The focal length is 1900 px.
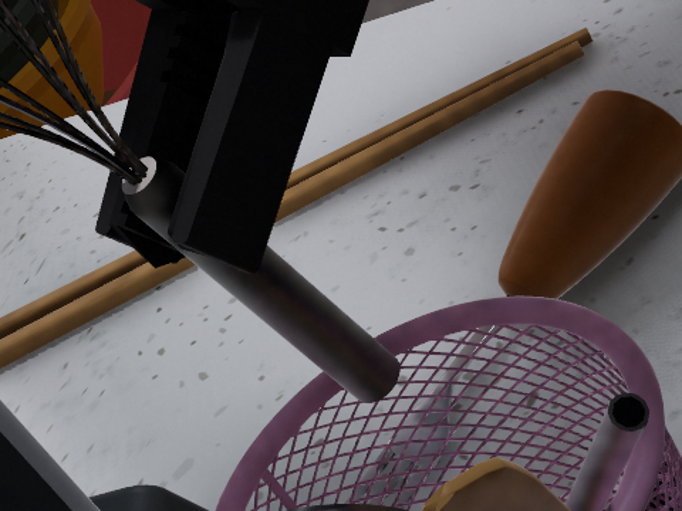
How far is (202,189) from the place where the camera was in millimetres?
287

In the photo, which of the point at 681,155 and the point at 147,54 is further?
the point at 681,155

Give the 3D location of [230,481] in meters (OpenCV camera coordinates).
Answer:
(-0.020, 0.041, 0.347)

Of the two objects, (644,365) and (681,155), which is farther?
(681,155)

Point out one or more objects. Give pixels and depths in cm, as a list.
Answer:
- metal whisk (307, 321): 31.4 cm
- pink mesh utensil cup (326, 388): 35.6 cm
- wooden chopstick (473, 107): 57.5 cm
- thin metal tube (623, 413): 26.2 cm
- fork (588, 212): 48.2 cm

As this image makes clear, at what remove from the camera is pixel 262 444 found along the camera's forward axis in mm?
351

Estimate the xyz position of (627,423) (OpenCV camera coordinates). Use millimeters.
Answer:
(39, 23, 262)

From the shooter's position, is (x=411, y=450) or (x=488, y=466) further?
(x=411, y=450)

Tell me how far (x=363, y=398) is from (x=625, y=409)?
2.99 inches

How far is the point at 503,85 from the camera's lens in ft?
1.88

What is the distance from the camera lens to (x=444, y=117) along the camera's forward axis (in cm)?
57.6

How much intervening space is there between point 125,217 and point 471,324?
8.1 cm

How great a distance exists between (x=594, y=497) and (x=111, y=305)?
0.33 meters

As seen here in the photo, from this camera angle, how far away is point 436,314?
0.35 meters

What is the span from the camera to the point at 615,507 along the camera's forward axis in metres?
0.29

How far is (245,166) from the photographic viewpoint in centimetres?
29.2

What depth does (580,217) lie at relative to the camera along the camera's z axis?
0.48 m

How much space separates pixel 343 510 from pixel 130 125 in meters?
0.07
